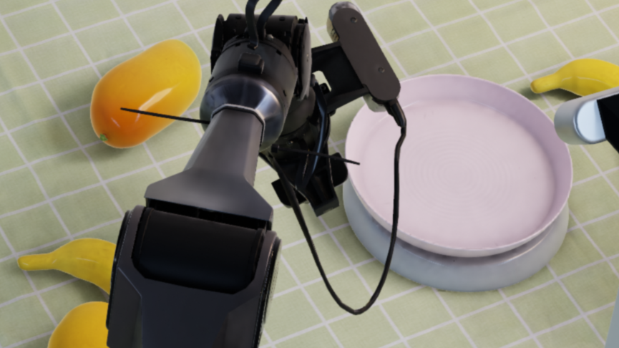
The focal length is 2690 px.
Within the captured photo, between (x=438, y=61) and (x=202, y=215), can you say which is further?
(x=438, y=61)

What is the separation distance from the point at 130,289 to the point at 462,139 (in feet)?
2.035

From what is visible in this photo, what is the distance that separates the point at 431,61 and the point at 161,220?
671mm

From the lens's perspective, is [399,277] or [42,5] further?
[42,5]

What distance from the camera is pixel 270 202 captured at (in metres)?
2.158

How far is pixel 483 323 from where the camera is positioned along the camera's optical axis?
210.2 cm

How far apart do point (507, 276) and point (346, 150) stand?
0.163m

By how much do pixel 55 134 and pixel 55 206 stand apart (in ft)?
0.245

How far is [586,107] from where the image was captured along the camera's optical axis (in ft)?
4.835

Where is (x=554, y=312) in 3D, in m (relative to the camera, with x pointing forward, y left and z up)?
(2.117, -0.193, -0.109)

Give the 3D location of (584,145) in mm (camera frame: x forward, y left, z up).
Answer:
(2234, -228, 23)

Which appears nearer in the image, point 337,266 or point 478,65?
point 337,266

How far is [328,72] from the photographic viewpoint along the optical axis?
6.458 feet

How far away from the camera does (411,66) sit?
2.270 m

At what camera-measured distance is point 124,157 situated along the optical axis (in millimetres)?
2170

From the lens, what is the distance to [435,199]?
7.039 feet

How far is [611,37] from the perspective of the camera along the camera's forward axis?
231.8cm
